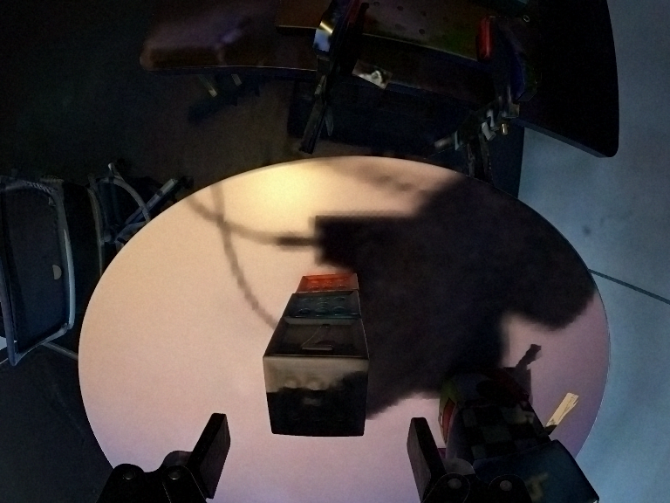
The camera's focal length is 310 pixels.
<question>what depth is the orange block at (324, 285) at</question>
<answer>27.7 centimetres</answer>
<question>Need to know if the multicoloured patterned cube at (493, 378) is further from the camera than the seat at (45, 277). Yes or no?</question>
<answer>no</answer>
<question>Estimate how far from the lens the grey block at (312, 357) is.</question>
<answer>14.8 centimetres</answer>
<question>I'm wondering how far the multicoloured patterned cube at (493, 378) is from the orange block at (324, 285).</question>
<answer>21.9 centimetres</answer>
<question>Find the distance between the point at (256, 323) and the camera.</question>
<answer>31.8 centimetres</answer>
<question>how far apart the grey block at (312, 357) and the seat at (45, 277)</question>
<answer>82.8 centimetres</answer>
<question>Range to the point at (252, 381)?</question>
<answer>33.4 centimetres</answer>
